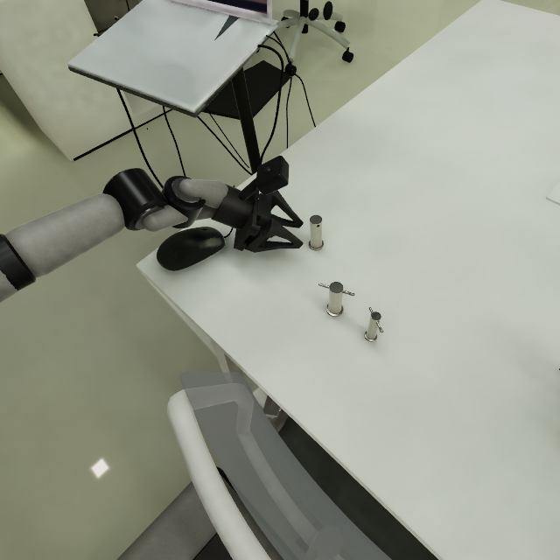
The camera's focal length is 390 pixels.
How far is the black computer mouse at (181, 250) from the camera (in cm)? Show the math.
Physical span: about 11.3 cm
Opposite edges: (158, 262), (219, 231)
Span in the image = sqrt((219 - 158)^2 + (262 - 231)^2) = 68 px
Distance = focal length * physical span / span in the image = 390 * 11.3 / 68 = 64.8 cm
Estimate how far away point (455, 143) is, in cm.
77.4
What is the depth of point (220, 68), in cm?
67.6
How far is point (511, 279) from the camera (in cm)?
60.0
